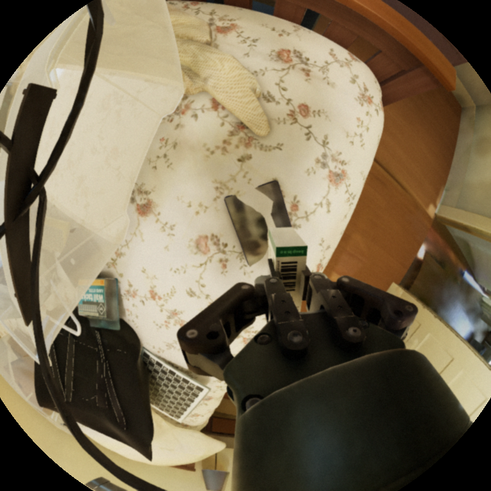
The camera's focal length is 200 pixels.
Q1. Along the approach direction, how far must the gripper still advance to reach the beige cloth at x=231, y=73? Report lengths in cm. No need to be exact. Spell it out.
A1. twelve centimetres

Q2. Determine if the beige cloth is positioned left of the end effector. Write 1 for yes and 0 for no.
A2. 1

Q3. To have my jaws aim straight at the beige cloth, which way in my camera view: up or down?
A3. up

